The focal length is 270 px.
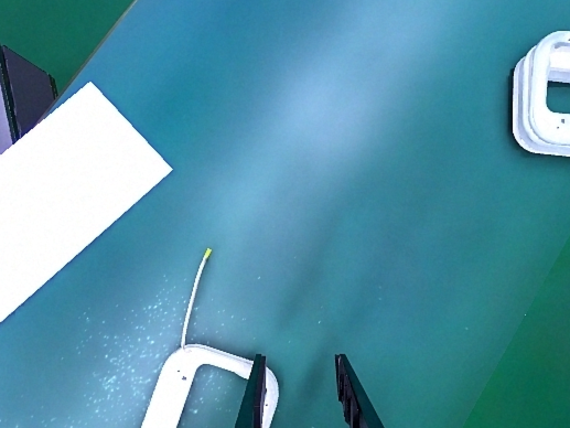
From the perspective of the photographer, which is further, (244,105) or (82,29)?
(82,29)

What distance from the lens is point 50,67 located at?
969 mm

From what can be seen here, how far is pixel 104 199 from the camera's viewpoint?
0.713ft

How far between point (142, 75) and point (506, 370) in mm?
391

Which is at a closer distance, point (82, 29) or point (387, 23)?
point (387, 23)

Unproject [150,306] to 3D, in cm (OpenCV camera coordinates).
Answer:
(-10.7, 7.2, 22.1)

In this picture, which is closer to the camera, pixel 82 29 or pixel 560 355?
pixel 560 355

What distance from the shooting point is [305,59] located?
0.753 feet

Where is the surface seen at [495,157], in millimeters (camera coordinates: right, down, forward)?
(184, -51, 237)

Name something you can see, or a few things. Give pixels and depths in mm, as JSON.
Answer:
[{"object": "white card", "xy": [43, 225], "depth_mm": 215}]

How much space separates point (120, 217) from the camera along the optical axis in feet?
0.723

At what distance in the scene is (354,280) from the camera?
23.0cm

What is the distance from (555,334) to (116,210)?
14.87 inches

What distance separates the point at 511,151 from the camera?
23.8cm

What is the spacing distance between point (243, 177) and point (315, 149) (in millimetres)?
66

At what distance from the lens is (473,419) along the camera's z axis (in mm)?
233

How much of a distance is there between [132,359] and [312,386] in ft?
0.470

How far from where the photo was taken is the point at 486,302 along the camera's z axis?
0.235m
